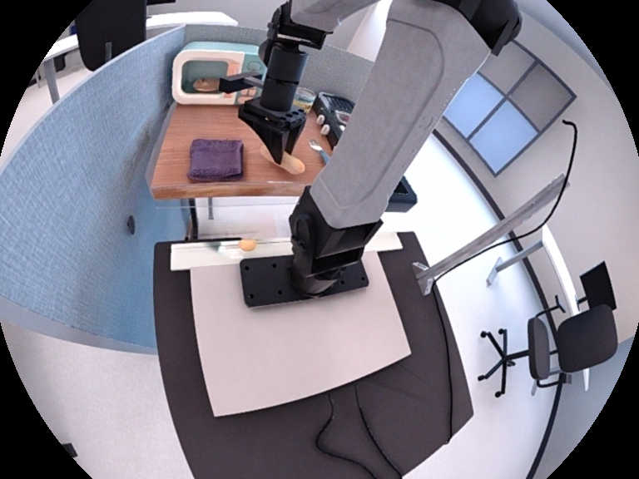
Who's closer to the camera, the purple cloth at pixel (217, 165) or the spot at pixel (309, 401)? spot at pixel (309, 401)
From the camera's viewpoint, is the spot at pixel (279, 359) closer in than the yellow elongated food at pixel (290, 164)? Return a boolean. true
Tell me the distance from the camera to the spot at pixel (280, 151). [inches] Number only. 14.8
Length of the straight line joining the yellow elongated food at pixel (290, 164) and the purple cloth at pixel (217, 165)? [inches] Number only. 5.3
Give the depth of the spot at pixel (472, 351) relative to the camera. [inches] Number only. 51.2
From this vantage point, how far off is the spot at pixel (365, 437)? [inches] Number only. 9.7
Need to know if the spot at pixel (230, 101) is further from the camera than the spot at pixel (552, 212). Return a boolean. true
How far from the spot at pixel (280, 151) is the spot at pixel (279, 359)? [inches] Number only. 13.0
